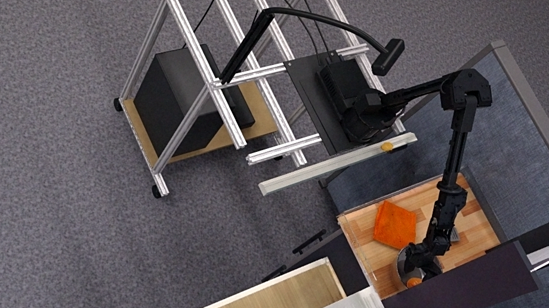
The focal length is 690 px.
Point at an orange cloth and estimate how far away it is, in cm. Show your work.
Position in the image: (388, 218)
Endpoints: (375, 218), (415, 233)
Apparent span = sqrt((415 - 375)^2 + (233 - 218)^2) = 43 px
Physical span: about 10.3 cm
Distance = focal length * physical span / apparent span = 690 * 10.3 / 43 = 165.3 cm
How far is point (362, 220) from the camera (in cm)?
156.1
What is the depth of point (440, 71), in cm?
271.0
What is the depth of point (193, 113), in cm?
167.5
